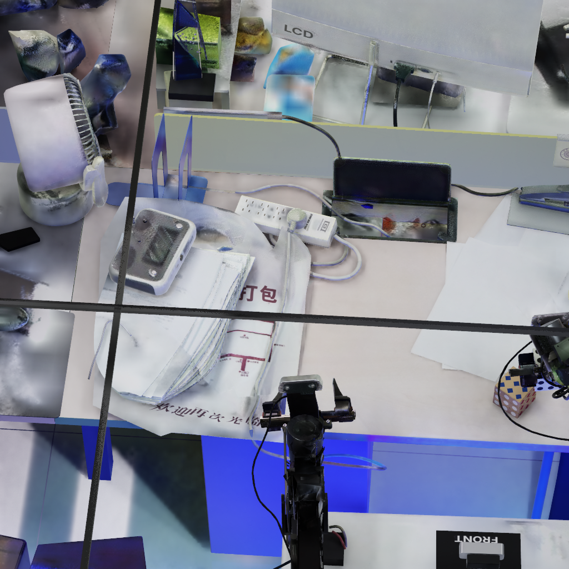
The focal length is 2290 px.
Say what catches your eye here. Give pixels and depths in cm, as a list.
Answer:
- desk fan (56, 133): 425.6 cm
- flat grey plate (555, 224): 447.7 cm
- black slab (32, 238): 444.9 cm
- black hinged lid (350, 186): 450.6 cm

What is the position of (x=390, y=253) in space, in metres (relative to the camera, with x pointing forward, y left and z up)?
(4.440, -0.205, 0.060)

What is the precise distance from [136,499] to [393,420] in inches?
37.41

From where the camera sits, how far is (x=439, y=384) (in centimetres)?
426.0

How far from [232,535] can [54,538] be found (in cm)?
40.2

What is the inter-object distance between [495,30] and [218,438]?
0.96 meters

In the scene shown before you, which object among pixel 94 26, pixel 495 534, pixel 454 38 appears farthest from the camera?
pixel 94 26

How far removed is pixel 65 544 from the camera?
4556mm

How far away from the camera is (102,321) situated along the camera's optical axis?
14.022ft

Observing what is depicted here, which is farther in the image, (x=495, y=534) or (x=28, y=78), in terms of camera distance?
(x=28, y=78)

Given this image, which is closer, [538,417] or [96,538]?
[538,417]

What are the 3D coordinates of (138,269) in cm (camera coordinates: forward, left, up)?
(426.5, 27.2, 2.8)

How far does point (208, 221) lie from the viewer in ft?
14.51

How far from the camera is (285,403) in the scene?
4.07 metres

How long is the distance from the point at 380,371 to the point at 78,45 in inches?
37.02

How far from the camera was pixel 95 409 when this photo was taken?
13.869ft

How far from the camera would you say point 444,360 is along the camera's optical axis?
4.29 meters

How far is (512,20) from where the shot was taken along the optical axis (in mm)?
4336
